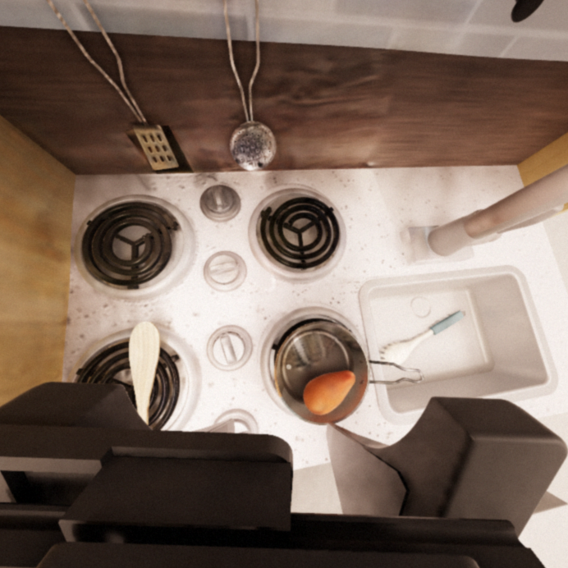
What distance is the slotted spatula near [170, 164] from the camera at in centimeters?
24.1
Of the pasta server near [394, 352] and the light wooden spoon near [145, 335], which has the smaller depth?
light wooden spoon
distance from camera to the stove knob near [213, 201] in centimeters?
26.5
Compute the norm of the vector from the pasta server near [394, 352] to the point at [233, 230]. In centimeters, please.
30.0
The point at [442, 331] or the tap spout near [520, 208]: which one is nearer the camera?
tap spout near [520, 208]
